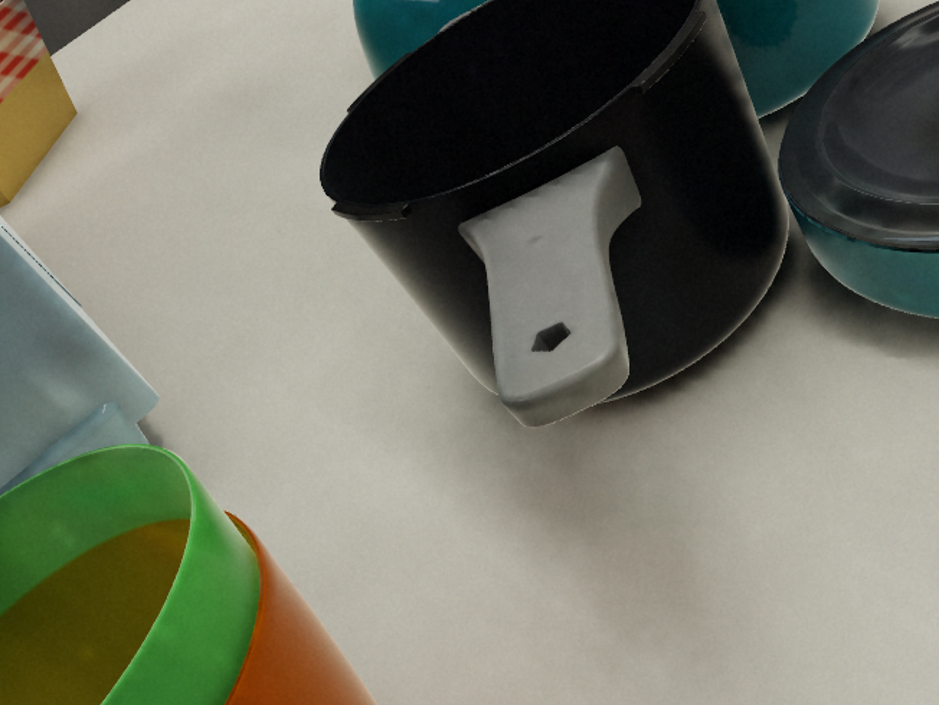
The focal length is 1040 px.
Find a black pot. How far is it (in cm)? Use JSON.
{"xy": [510, 218], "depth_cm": 22.4}
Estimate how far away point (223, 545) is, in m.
0.154
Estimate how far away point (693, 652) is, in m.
0.215
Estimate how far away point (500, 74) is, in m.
0.328
